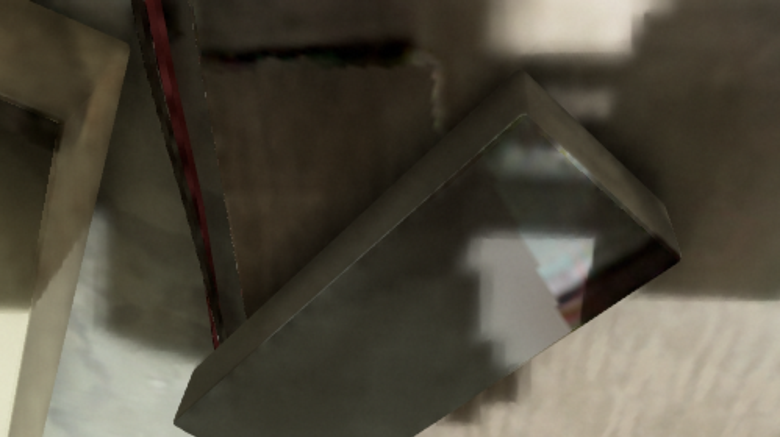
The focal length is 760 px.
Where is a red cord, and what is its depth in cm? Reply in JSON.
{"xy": [180, 135], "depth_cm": 17.0}
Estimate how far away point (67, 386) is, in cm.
22.9
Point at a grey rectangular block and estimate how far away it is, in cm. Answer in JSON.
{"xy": [427, 312], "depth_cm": 14.9}
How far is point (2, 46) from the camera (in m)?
0.139
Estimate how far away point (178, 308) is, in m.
0.206
